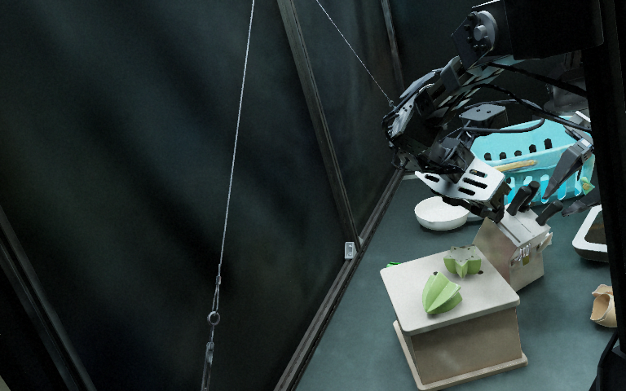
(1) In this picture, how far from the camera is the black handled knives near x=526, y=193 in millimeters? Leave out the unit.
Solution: 685
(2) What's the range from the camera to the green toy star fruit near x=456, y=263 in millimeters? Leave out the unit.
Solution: 635
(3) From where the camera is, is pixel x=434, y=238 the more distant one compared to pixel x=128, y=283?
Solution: Yes.
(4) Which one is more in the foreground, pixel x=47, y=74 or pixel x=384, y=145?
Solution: pixel x=47, y=74
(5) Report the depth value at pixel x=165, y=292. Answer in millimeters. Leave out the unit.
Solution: 517
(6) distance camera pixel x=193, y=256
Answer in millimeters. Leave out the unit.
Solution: 563
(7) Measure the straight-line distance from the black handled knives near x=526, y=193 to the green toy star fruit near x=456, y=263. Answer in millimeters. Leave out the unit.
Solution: 157
